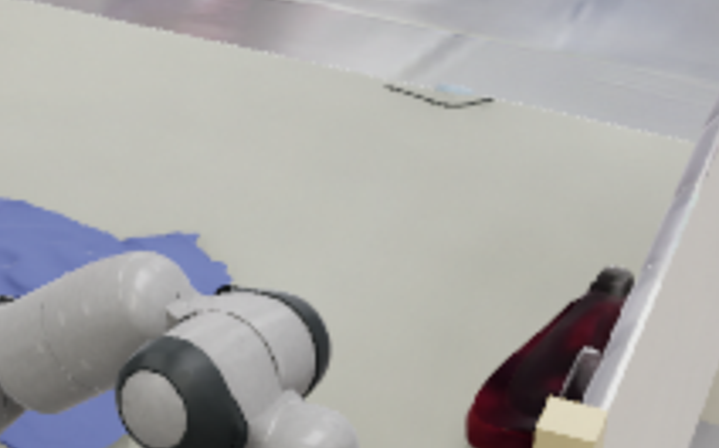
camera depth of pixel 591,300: 2.66 meters
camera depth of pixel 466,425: 2.64 meters
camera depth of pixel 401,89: 3.32 meters
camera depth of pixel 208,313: 1.90 meters
